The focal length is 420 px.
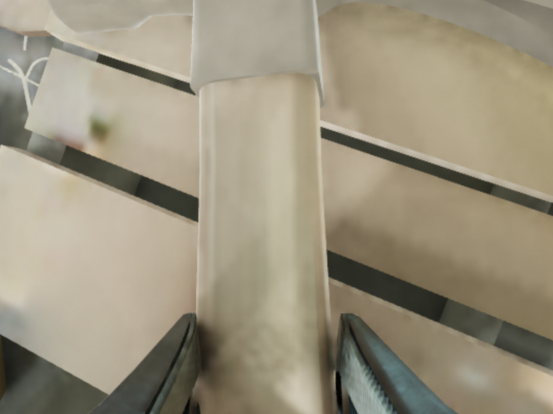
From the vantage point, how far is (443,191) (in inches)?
5.59

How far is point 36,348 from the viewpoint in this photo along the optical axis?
16.1 centimetres

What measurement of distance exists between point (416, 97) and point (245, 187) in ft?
0.250

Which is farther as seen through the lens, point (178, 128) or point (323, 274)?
point (178, 128)

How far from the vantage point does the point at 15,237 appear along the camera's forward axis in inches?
6.46

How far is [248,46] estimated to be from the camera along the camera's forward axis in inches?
3.80

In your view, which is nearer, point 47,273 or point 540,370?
point 540,370

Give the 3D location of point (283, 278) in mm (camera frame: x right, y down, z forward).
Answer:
(1, 15, 87)

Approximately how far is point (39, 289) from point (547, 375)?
177 mm

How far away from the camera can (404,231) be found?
14.4cm

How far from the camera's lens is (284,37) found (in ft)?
0.313

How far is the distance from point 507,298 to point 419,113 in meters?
0.066

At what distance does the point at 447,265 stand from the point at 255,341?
8.3 cm

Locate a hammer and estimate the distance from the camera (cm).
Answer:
[258, 30], 9.7 cm

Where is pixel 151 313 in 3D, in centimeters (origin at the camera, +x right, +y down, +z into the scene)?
(-4.6, 3.9, 15.2)

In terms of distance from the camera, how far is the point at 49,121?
0.564ft

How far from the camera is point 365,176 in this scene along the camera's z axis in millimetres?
147

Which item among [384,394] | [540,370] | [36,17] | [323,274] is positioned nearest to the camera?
[384,394]
